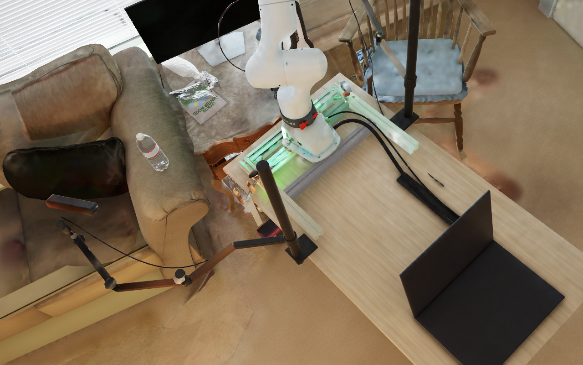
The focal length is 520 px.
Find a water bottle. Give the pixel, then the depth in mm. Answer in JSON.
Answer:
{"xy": [151, 149], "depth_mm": 1909}

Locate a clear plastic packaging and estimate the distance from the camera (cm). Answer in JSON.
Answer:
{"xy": [207, 80], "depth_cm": 232.4}

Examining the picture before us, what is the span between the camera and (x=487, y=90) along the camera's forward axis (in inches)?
108.85

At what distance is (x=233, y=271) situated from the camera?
8.266 ft

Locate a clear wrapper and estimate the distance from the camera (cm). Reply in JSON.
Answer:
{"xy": [197, 96], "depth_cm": 229.5}

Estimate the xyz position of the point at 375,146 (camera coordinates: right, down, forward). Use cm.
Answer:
(30.6, -13.2, 189.6)

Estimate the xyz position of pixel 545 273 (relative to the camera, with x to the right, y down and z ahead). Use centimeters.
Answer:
(77.2, 27.5, 158.2)

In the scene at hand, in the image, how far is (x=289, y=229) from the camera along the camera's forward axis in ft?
5.040

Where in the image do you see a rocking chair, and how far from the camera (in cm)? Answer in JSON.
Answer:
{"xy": [472, 11], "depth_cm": 219.1}

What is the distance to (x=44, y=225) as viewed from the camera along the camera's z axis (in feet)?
7.560

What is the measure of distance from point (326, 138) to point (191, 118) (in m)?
0.766

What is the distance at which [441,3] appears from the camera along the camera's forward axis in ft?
7.903

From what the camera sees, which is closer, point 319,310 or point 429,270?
point 429,270

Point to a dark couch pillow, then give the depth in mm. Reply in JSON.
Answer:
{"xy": [70, 166], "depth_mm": 2072}

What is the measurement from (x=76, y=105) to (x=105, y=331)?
108.0 centimetres

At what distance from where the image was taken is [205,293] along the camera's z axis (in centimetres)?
248.9

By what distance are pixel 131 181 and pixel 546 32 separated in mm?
2352

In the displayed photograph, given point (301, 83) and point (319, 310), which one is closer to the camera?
point (301, 83)

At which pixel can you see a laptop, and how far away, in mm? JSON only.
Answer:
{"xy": [484, 283], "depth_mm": 1576}

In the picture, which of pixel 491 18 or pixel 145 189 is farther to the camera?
pixel 491 18

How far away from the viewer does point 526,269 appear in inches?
62.01

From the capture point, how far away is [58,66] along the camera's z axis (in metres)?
2.156

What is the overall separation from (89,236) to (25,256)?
31.2 centimetres
